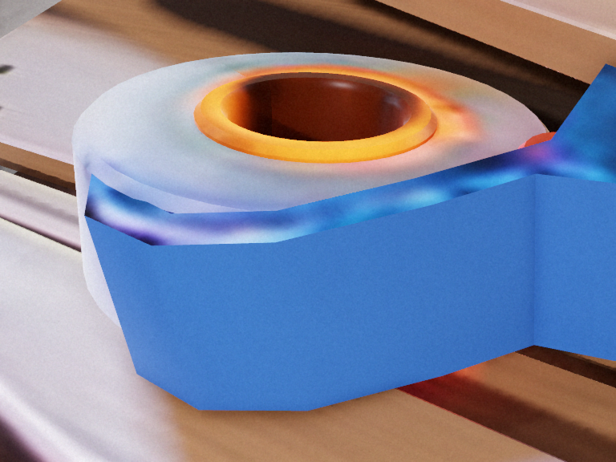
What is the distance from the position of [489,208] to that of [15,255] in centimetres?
16.4

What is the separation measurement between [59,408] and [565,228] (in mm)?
138

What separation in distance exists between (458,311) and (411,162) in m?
0.042

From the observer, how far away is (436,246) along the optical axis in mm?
209

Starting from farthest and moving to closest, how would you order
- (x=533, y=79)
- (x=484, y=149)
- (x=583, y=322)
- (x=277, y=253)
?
(x=533, y=79), (x=484, y=149), (x=583, y=322), (x=277, y=253)

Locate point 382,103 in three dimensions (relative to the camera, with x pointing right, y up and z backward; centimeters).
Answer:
(2.3, 3.9, -28.2)

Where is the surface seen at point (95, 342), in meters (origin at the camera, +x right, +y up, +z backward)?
(-0.061, -0.032, -0.263)

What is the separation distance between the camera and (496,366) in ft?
0.880

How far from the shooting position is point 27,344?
10.51 inches

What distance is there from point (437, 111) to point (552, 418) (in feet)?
0.310

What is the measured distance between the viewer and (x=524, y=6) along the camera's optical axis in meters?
0.262

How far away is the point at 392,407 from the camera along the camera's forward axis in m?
0.228

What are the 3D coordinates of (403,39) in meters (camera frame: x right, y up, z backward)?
(0.046, 0.091, -0.441)

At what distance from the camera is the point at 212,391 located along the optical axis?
0.229m

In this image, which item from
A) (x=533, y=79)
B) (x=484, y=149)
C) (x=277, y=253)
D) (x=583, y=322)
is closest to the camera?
(x=277, y=253)

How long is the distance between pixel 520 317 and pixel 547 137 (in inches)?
1.78

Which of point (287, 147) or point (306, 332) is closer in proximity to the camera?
point (306, 332)

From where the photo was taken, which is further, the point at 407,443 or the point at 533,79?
the point at 533,79

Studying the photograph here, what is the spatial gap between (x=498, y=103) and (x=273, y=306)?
4.49 inches

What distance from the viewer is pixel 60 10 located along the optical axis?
0.545 metres

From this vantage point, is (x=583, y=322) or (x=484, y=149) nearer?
(x=583, y=322)

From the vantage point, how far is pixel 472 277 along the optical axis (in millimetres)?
218

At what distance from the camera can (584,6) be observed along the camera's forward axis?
0.836 ft
